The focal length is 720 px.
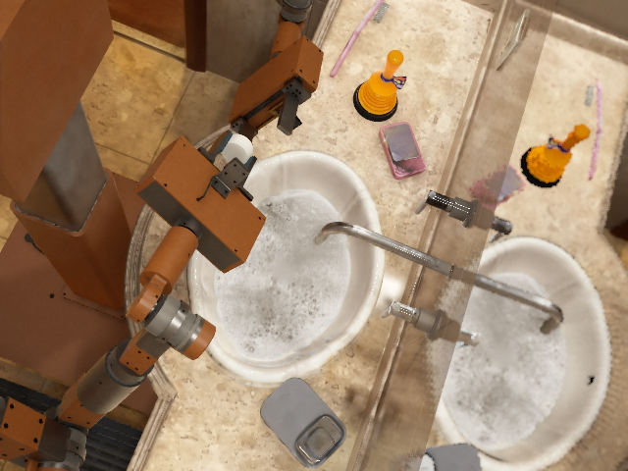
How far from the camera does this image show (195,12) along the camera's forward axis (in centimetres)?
209.7

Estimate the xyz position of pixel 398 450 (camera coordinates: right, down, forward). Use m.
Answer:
(0.123, 0.312, 1.049)

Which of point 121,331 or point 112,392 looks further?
point 121,331

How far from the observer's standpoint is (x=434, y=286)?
1245 millimetres

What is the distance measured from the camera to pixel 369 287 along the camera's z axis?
1420 millimetres

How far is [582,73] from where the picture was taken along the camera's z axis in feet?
2.848

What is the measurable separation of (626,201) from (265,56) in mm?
1732

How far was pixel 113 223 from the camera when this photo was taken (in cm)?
144.9

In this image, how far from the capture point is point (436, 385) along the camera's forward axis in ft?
3.243

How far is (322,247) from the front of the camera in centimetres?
152.9

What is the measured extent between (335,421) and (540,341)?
596 millimetres

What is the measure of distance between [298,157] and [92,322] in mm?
762

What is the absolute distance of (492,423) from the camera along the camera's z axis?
716 millimetres

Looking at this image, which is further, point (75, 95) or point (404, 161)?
point (404, 161)

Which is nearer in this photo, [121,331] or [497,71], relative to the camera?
[497,71]

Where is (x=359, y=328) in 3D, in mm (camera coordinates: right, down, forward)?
(88, 178, 1392)

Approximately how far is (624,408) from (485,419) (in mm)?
265

